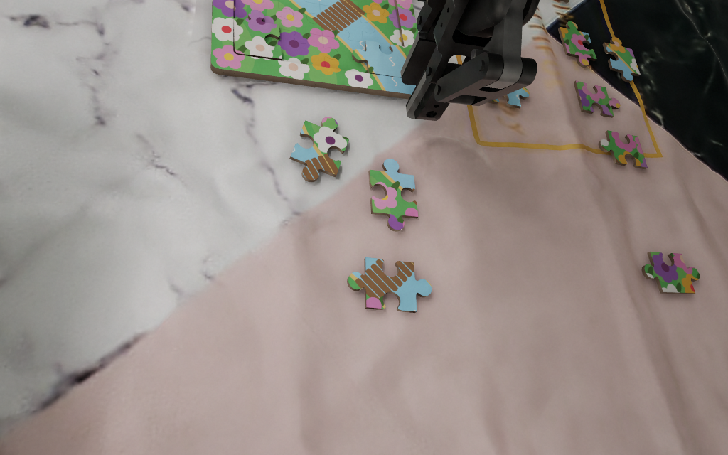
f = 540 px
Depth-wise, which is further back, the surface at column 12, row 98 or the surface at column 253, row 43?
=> surface at column 253, row 43
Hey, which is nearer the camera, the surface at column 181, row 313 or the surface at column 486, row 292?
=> surface at column 181, row 313
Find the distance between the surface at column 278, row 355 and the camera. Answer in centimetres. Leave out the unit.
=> 27.0
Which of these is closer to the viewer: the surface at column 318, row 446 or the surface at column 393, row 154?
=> surface at column 318, row 446
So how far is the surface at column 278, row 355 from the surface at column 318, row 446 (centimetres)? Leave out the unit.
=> 4.7
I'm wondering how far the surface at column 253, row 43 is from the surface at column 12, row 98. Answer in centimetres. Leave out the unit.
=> 14.1
